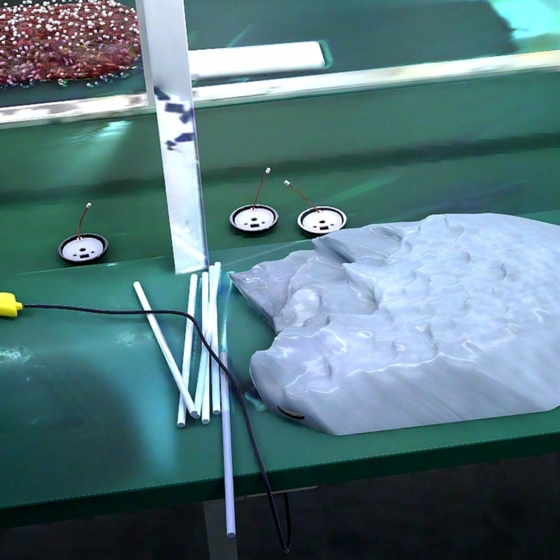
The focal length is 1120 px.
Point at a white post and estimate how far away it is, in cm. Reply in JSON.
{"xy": [170, 42], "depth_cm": 124.4}
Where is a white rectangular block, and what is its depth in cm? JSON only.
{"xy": [260, 55], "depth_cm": 191.3}
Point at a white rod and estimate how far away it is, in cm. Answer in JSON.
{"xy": [187, 399], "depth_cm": 120.9}
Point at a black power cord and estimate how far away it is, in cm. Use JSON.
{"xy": [289, 526], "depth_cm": 127.3}
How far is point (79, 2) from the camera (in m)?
2.105
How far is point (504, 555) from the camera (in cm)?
197.3
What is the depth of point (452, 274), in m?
1.311
